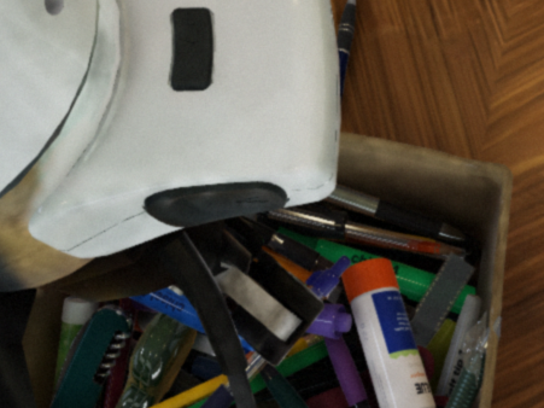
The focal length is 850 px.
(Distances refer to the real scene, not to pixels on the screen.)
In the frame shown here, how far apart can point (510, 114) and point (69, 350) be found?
0.308 meters

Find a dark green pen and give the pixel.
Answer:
(275,380)

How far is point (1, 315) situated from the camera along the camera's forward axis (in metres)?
0.227

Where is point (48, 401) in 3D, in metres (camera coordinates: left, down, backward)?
(0.121, 0.107, -0.482)

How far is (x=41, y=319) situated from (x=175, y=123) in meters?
0.303

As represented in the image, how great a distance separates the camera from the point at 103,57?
184 mm

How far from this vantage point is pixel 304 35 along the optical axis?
0.638 feet

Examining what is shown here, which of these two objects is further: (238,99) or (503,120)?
(503,120)

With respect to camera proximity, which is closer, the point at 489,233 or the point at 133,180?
the point at 133,180

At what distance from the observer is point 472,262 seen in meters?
0.495

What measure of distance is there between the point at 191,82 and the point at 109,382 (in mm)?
306

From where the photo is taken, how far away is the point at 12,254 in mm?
197

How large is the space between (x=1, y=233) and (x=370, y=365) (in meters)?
0.263

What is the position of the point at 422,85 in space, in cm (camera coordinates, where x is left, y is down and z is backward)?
(-10.2, -8.0, -56.2)

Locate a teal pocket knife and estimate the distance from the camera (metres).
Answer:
(76, 386), 0.452 metres

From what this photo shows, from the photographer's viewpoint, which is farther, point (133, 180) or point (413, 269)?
point (413, 269)

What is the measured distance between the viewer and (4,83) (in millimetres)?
162

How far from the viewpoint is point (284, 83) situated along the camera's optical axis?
0.624 feet

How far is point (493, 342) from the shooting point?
0.386 metres
